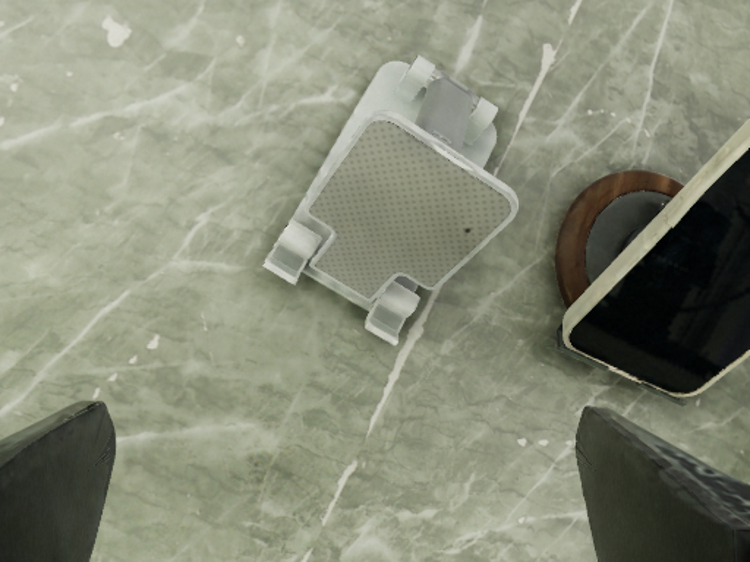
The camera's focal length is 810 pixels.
the spot at (x=447, y=158) left or right of hand - right
the spot at (x=255, y=41) left/right of gripper - left
left or right from the gripper to the spot at (x=690, y=201) - right
fingers to the spot at (x=255, y=41) forward along the approach axis - 24.9 centimetres
tool tip to the spot at (x=690, y=201) along axis - 15.1 centimetres
TCP approach distance the spot at (x=447, y=158) - 14.2 centimetres
